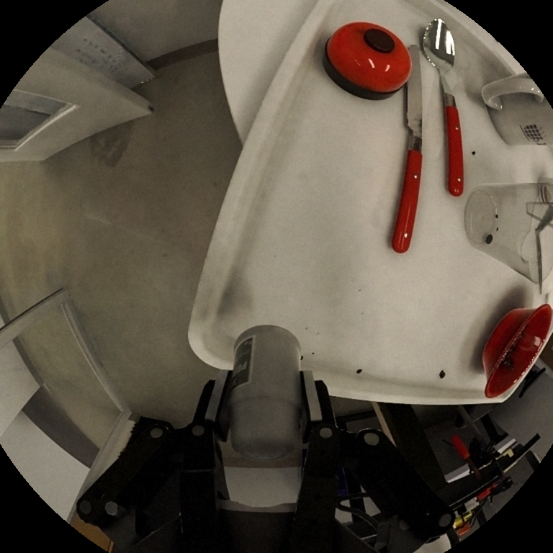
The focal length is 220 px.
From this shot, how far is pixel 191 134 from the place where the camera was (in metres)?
0.74

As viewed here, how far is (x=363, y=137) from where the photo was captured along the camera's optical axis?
5.49 inches

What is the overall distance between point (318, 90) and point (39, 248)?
1843 millimetres

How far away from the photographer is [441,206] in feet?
0.51

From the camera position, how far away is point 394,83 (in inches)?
3.93

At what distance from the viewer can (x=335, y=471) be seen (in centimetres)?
5.5

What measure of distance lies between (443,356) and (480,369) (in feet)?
0.44

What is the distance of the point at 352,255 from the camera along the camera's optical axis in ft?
0.57

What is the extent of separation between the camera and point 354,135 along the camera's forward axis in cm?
13.9

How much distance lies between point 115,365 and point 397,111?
179.7 cm

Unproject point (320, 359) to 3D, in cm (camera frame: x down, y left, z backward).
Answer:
(8.3, -4.4, -20.9)

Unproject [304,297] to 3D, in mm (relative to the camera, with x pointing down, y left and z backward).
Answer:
(18, -23, -186)

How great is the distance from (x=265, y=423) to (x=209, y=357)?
11.5cm

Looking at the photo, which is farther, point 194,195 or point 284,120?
point 194,195

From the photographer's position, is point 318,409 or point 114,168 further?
point 114,168

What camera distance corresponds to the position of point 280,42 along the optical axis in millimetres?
112

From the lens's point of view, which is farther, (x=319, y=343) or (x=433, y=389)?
(x=433, y=389)
